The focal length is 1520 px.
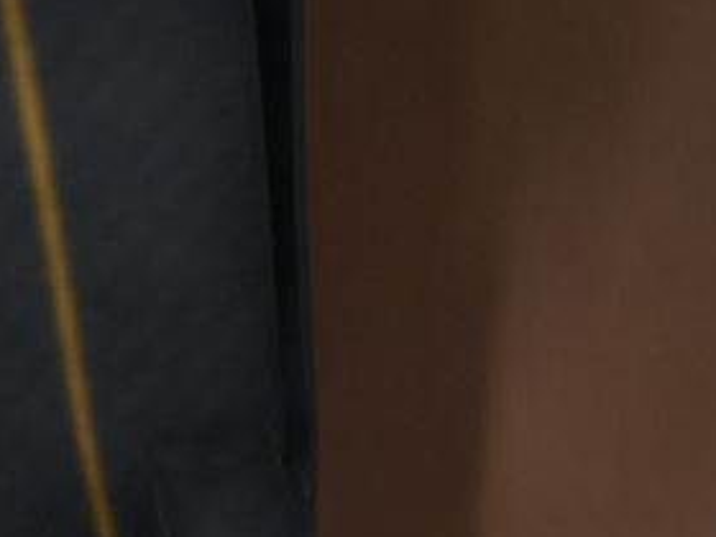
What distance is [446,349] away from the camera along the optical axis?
0.851 ft

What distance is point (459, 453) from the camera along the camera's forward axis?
0.27 metres

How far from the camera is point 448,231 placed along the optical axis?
0.25 metres

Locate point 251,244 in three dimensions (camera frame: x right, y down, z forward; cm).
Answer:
(-0.8, -0.2, 11.5)

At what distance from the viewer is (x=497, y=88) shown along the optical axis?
23.5cm

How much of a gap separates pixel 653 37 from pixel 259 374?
13.4cm

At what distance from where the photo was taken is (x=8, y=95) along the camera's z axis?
0.348 feet

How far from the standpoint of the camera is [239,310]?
0.385 ft

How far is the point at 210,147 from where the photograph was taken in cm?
11.0

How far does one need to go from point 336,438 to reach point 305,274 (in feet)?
0.47

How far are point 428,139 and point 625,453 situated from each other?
0.253 feet

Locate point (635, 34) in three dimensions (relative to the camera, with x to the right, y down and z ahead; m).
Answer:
(0.042, -0.036, 0.235)

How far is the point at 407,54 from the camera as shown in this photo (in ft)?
0.75

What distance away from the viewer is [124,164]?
110mm

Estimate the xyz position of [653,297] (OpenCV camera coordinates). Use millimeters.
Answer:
(50, 5, 262)
